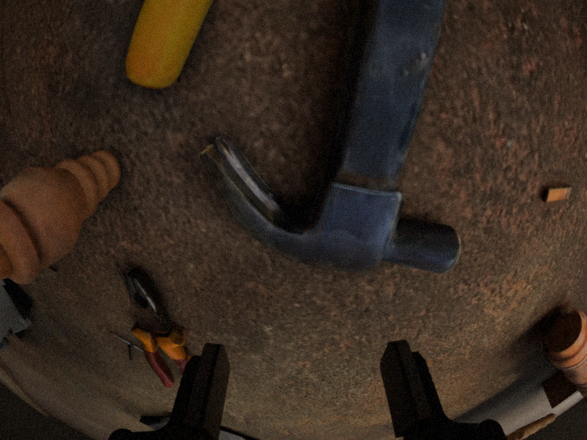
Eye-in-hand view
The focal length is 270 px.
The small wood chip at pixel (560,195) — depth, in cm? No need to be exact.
12 cm
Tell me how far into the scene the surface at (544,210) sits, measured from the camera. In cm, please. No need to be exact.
13 cm
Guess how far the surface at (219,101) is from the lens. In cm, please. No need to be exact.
11 cm
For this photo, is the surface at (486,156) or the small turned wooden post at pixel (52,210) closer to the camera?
the small turned wooden post at pixel (52,210)
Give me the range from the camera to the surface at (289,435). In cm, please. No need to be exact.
36 cm
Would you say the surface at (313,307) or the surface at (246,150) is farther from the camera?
the surface at (313,307)
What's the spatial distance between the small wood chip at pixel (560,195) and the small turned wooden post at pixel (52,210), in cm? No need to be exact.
28 cm
